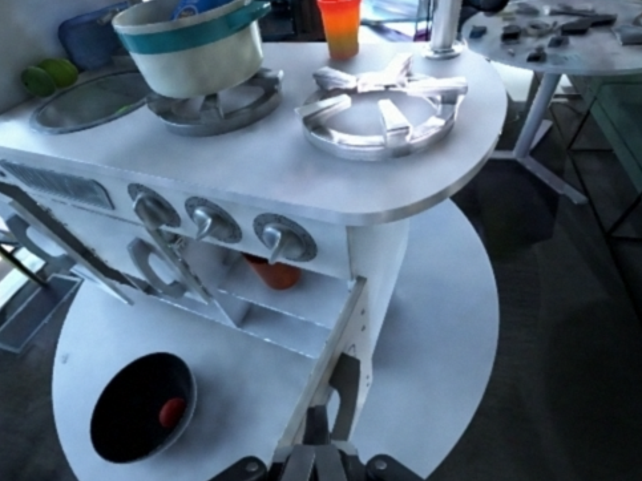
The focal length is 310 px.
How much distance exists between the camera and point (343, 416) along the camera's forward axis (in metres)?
0.224

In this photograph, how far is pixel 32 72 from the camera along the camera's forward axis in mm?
399

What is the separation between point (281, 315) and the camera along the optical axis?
580 mm

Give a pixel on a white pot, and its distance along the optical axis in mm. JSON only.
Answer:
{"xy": [160, 45], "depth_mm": 247}

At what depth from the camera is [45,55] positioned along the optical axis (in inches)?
16.99

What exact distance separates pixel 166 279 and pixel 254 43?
1.191 ft

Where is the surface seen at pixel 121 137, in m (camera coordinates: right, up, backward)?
(-0.201, 0.104, -0.314)

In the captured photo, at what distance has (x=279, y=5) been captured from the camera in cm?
135.7

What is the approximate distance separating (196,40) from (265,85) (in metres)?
0.073

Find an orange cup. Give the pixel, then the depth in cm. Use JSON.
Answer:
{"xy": [347, 33], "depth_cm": 34.8}

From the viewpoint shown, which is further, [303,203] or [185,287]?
[185,287]

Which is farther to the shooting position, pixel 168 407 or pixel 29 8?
pixel 168 407

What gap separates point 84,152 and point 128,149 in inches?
1.92

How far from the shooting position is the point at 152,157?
0.280 metres

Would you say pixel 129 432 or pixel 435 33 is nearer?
pixel 435 33

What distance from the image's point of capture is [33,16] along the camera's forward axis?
1.351 ft

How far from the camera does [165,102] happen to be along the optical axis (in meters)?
0.303

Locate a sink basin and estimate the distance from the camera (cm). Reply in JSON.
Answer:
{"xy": [100, 96], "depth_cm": 44.6}

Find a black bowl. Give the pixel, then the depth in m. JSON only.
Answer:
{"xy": [120, 420], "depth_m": 0.552}

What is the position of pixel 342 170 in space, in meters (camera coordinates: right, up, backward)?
(0.016, 0.052, -0.230)

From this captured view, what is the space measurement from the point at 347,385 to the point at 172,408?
43.9 centimetres
